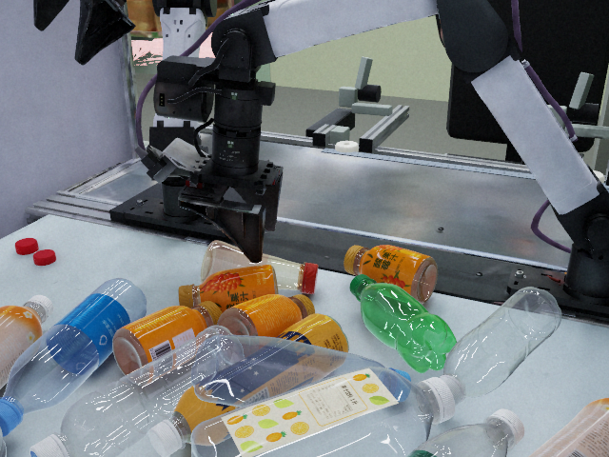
Q: distance from camera to pixel x=139, y=101?
A: ~789 mm.
Q: distance from camera to the green plastic bottle at x=386, y=313?
A: ~705 mm.
Q: distance from camera to the blue plastic bottle at x=35, y=381?
A: ~615 mm.
Q: distance from camera to the clear plastic bottle at x=534, y=324?
A: ~685 mm.
Q: distance from camera to pixel x=558, y=71?
A: ~1923 mm.
